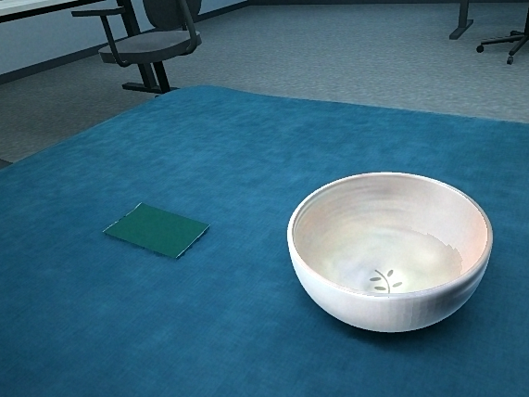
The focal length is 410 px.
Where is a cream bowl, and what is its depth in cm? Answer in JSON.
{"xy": [353, 246], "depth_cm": 28.8}
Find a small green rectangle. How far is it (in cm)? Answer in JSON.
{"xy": [140, 221], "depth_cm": 35.8}
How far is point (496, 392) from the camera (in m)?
0.205
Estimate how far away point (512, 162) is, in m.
0.386
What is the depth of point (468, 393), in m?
0.206
